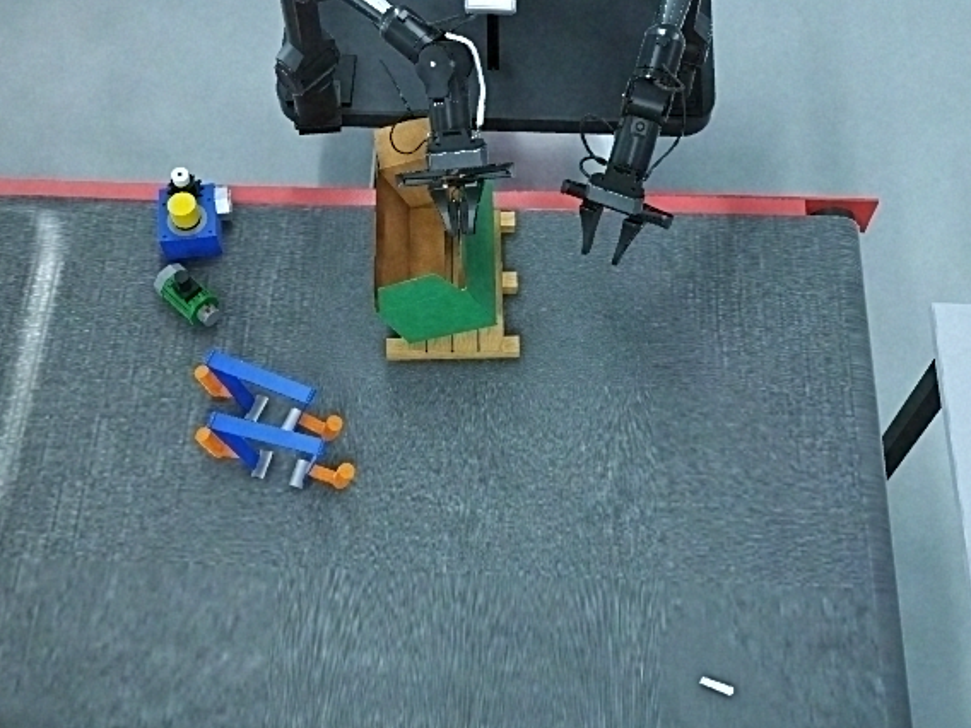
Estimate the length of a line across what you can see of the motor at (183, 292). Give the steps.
Real size ~ 11.3 cm
Edges: (160, 271), (215, 321)
Size in pixels = sqrt((215 - 160)**2 + (321 - 271)**2) = 74 px
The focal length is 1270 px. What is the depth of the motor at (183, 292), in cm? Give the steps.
Depth = focal length * real size / size in pixels = 1270 * 11.3 / 74 = 193.9 cm
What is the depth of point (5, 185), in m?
2.081
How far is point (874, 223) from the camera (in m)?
2.952
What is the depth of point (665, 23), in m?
1.736
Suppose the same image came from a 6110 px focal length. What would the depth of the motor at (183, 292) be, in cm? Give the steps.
Depth = focal length * real size / size in pixels = 6110 * 11.3 / 74 = 933.0 cm
